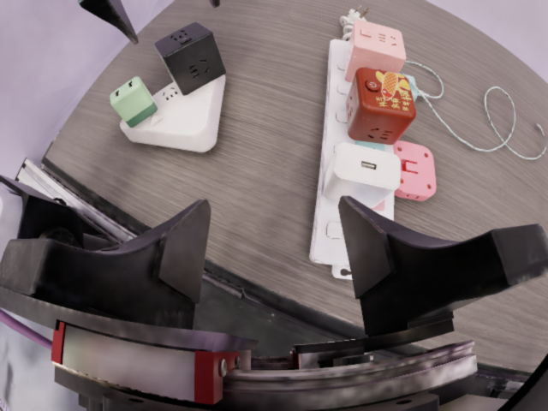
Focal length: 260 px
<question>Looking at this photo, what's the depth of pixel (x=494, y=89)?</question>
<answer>12.5 in</answer>
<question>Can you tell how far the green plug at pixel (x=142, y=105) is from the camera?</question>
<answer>9.6 in</answer>
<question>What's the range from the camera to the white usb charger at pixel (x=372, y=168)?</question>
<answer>7.5 in</answer>
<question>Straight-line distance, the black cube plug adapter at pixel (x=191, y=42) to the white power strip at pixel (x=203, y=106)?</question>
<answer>2.9 in</answer>
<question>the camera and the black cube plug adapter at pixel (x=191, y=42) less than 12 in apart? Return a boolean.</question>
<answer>True</answer>
